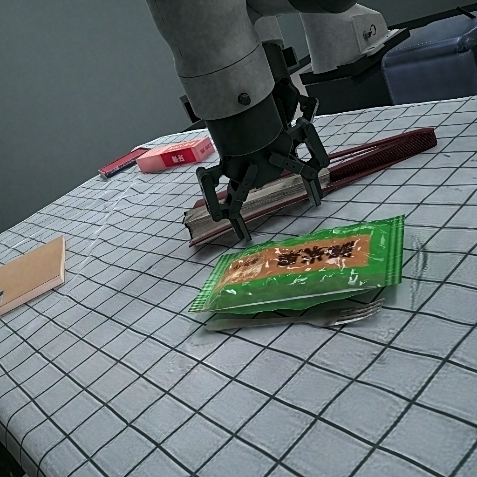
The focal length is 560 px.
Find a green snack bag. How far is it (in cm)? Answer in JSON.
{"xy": [378, 244], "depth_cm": 48.9}
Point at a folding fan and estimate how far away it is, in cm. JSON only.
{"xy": [361, 164], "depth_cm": 68.0}
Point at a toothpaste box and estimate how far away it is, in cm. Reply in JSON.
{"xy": [189, 149], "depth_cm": 107.0}
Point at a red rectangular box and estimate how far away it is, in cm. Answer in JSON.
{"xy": [118, 167], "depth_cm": 129.6}
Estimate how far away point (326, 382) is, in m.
0.393
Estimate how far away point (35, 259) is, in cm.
91.6
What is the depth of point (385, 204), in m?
0.598
